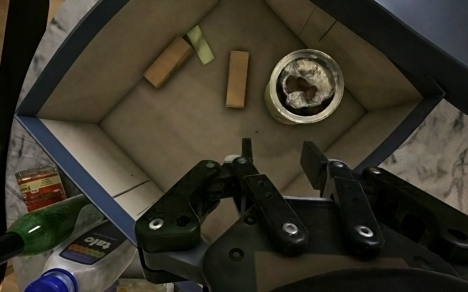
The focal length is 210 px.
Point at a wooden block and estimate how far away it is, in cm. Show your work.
Pixel: (180, 49)
Opposite edges: (150, 82), (187, 42)
Size in the image = sqrt((187 - 150)^2 + (82 - 42)^2) = 54 px
Actual size ≈ 7.5 cm
Depth = focal length * actual size / size in the image = 210 * 7.5 / 54 = 29.2 cm
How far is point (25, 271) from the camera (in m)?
0.326
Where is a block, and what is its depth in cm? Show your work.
Pixel: (238, 92)
Opposite edges: (234, 107), (239, 51)
Size in the image = sqrt((239 - 234)^2 + (107 - 51)^2) = 56 px
Actual size ≈ 7.7 cm
Depth = focal length * actual size / size in the image = 210 * 7.7 / 56 = 28.9 cm
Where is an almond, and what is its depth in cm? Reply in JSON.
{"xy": [291, 86], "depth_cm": 25.3}
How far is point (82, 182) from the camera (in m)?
0.205
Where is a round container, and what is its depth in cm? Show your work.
Pixel: (325, 81)
Opposite edges: (266, 86), (344, 86)
Size in the image = 344 - 266 = 78 px
Actual size ≈ 8.9 cm
Depth = focal length * actual size / size in the image = 210 * 8.9 / 78 = 24.0 cm
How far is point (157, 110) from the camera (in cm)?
30.9
